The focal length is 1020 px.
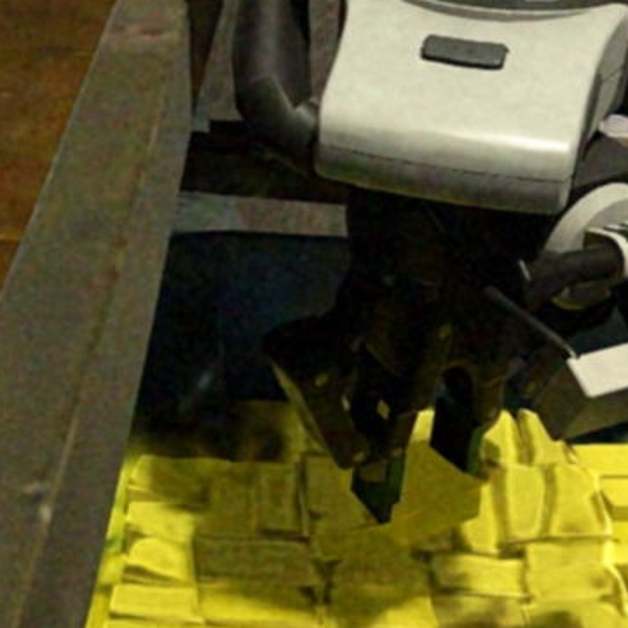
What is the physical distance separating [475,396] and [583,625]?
0.103 metres

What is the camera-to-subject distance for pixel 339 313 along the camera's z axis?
349mm

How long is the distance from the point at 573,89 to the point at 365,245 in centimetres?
10.1

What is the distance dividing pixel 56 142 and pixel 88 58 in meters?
0.068

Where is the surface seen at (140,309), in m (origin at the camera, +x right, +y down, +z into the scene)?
(-0.046, -0.001, 0.268)

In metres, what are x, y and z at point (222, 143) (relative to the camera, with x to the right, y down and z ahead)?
(-0.040, -0.073, 0.441)

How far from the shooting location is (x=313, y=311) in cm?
49.1

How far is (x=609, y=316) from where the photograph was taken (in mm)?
330

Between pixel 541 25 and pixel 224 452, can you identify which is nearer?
pixel 541 25

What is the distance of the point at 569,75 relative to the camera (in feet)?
0.834

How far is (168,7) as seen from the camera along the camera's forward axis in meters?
0.350

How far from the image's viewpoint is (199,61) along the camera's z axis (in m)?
0.401

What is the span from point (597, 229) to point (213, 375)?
25.3cm

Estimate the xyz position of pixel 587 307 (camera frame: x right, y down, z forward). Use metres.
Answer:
(0.084, -0.002, 0.320)

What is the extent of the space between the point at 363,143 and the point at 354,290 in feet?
0.352

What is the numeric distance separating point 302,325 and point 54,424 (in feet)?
0.539

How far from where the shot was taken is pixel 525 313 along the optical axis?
0.261 metres

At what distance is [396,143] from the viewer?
0.808 feet

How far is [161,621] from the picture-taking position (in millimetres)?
392
